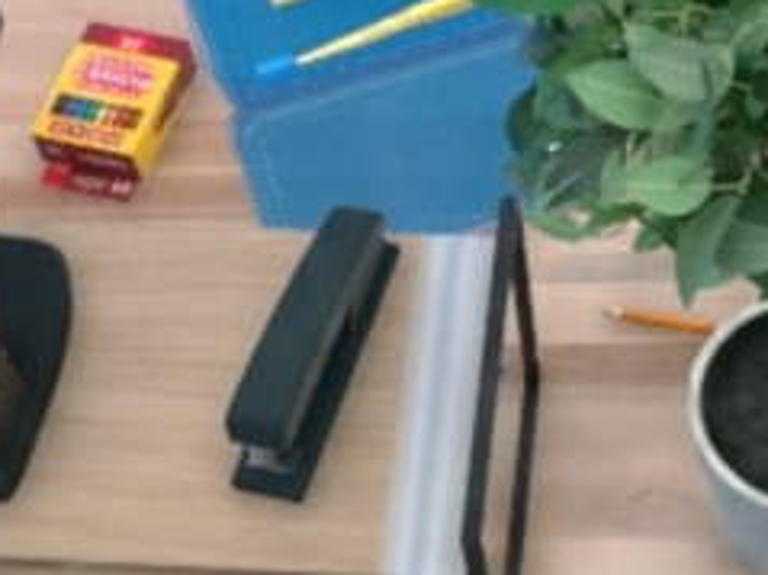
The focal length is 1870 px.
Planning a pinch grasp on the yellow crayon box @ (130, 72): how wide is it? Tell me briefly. roughly 3.0 in
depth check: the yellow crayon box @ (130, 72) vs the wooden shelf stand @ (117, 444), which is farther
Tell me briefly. The yellow crayon box is further.
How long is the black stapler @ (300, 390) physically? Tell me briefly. around 6.2 in
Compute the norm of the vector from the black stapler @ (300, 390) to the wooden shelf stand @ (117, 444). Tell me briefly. ~4.5 in
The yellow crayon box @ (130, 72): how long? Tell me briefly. Estimated 4.6 in.
